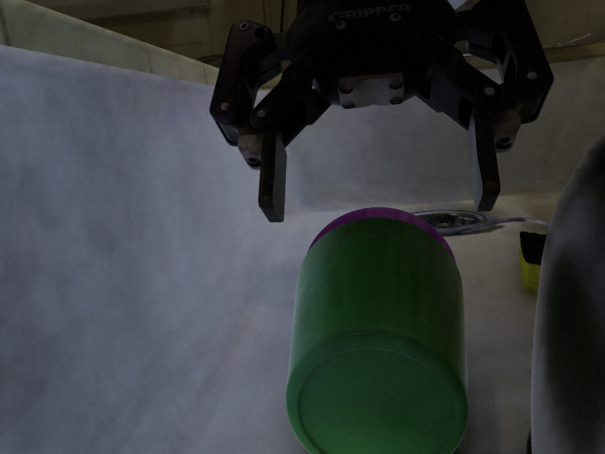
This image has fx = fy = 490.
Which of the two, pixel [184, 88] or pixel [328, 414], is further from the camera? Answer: pixel [184, 88]
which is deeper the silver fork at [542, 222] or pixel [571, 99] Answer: pixel [571, 99]
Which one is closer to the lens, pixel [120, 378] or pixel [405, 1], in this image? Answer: pixel [120, 378]
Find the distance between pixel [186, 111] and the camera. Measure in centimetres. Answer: 34.4cm
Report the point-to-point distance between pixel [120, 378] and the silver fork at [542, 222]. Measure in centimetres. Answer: 41.5cm
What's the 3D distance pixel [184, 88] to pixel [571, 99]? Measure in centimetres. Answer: 51.9cm
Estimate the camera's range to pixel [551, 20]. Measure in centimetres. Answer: 83.2cm
